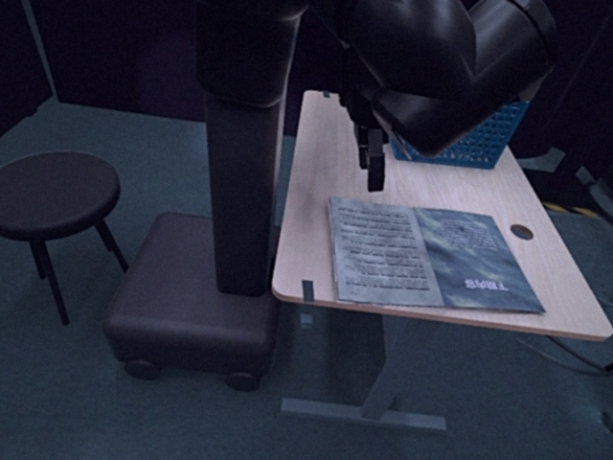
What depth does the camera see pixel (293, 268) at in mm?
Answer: Pixel (293, 268) appears at a camera distance of 692 mm.
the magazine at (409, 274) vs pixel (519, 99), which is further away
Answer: Comparing pixel (519, 99) and the magazine at (409, 274), the more distant object is the magazine at (409, 274).
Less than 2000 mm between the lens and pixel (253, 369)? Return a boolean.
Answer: true
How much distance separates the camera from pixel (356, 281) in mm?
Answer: The camera's distance to pixel (356, 281) comes out to 675 mm.
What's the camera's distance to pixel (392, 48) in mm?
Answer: Seen from the camera, pixel (392, 48) lies at a depth of 274 mm.
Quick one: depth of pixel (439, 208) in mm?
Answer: The distance between the lens and pixel (439, 208) is 869 mm.
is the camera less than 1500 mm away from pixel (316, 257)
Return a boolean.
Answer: true
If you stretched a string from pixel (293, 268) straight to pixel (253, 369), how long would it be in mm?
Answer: Pixel (293, 268) and pixel (253, 369) are 486 mm apart.
